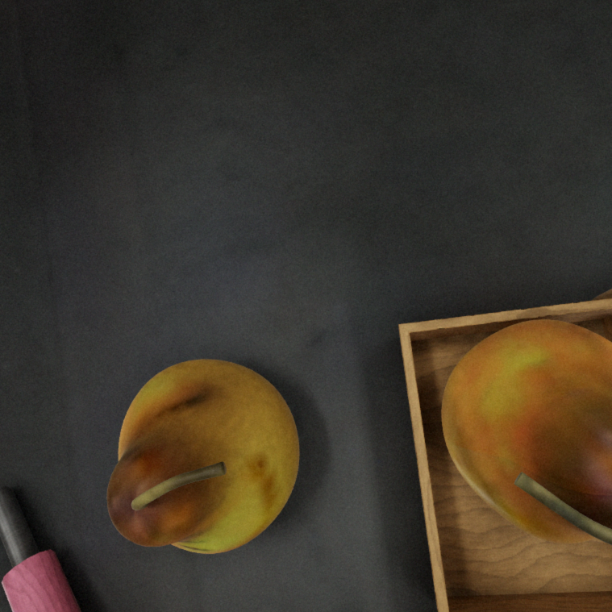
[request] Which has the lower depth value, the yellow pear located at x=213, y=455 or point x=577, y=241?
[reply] yellow pear located at x=213, y=455
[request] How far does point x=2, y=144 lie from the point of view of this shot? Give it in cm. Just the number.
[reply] 29.8
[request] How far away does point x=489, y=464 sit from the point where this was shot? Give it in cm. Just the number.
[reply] 15.1
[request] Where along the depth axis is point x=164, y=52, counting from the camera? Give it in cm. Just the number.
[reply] 28.5
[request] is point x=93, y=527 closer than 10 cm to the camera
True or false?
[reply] false
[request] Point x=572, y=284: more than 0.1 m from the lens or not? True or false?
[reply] true
